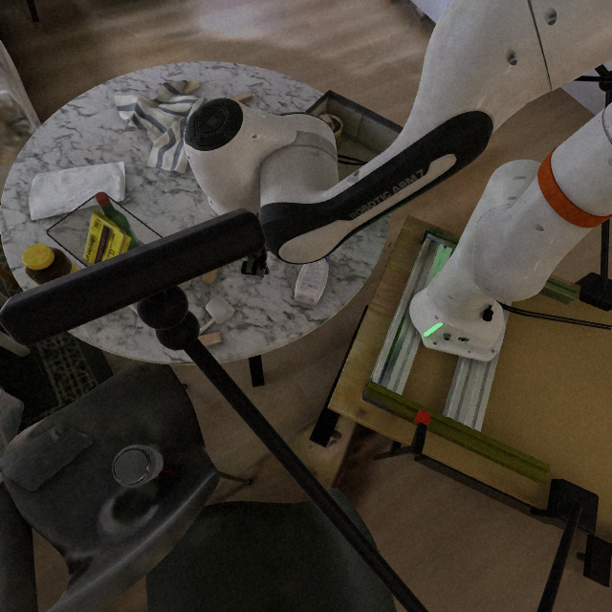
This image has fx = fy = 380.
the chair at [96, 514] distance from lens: 96.0 cm.
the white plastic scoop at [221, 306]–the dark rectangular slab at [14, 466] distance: 68.1 cm.
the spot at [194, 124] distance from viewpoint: 41.1 cm.
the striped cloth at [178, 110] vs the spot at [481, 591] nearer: The striped cloth at [178, 110].
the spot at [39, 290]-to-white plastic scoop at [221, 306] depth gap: 61.6 cm.
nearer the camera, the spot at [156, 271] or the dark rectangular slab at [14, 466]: The spot at [156, 271].
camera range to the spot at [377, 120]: 107.5 cm.
